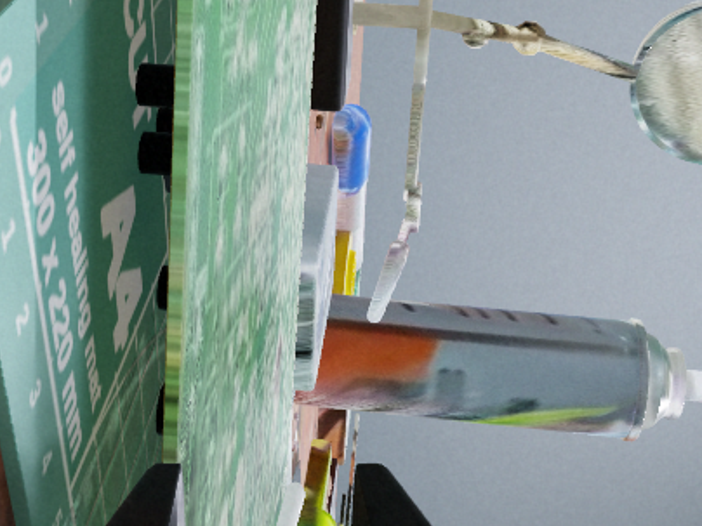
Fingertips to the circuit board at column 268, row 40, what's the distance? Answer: ~0.08 metres
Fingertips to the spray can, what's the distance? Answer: ~0.30 metres
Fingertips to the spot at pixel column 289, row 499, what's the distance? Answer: ~0.27 metres
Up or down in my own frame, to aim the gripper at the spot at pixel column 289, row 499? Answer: down
